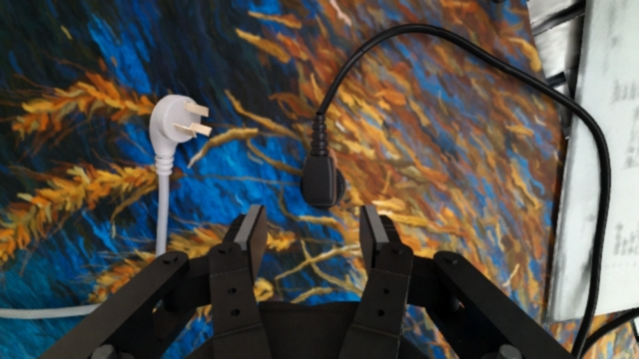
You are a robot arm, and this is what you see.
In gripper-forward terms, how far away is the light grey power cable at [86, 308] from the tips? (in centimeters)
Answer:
7.1 centimeters in the pointing direction.
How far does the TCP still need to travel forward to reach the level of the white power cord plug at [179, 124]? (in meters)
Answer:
About 0.077 meters along the axis.
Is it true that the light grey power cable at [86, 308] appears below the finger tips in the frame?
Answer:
Yes.
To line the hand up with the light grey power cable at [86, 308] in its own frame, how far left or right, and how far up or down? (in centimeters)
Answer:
In the tool frame, pointing the fingers straight at the light grey power cable at [86, 308] calls for a shift of 19.4 centimeters to the left and 12.1 centimeters down.
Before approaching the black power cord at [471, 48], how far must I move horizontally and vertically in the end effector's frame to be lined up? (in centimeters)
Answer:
To center the black power cord at [471, 48] on the tool axis, the gripper moves 10.6 centimeters to the right and 8.4 centimeters up.
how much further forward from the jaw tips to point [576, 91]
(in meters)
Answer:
About 0.089 meters.
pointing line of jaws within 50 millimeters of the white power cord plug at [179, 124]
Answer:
No
